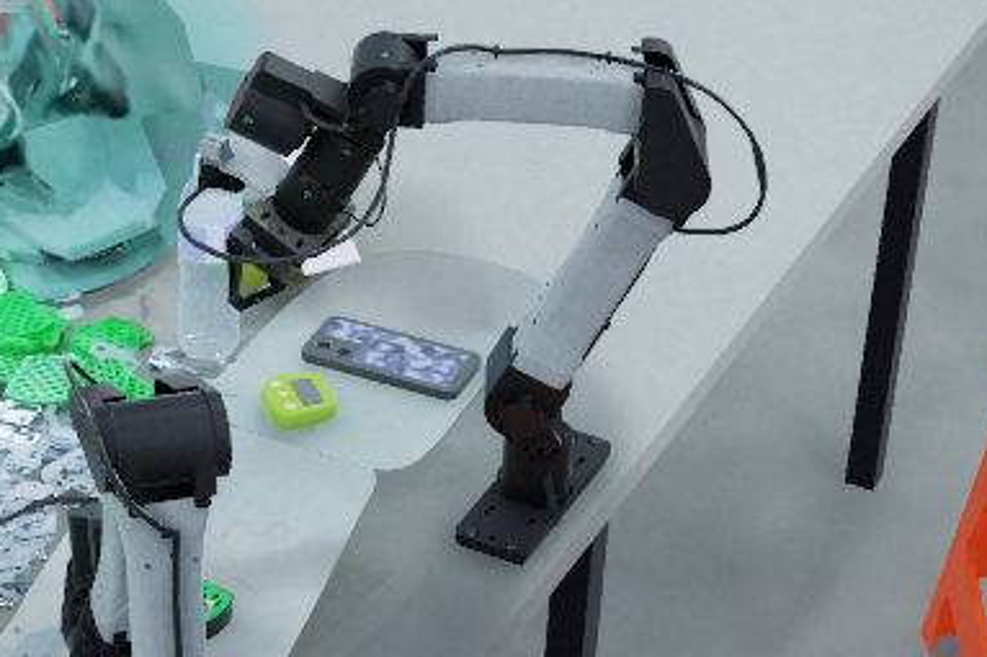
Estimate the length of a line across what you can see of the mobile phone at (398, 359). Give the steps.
True size: about 16.5 cm
Opposite edges: (312, 336), (471, 379)
Apparent size = sqrt((471 - 312)^2 + (379 - 336)^2) = 165 px
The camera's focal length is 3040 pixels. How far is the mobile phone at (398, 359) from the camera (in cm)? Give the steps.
Distance from the camera = focal length * true size / apparent size = 3040 * 16.5 / 165 = 304.0 cm
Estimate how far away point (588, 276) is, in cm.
259.0
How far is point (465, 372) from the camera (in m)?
2.90
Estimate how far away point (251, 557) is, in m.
2.65
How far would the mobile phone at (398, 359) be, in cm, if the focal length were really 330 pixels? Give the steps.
Distance from the camera = focal length * true size / apparent size = 330 * 16.5 / 165 = 33.0 cm
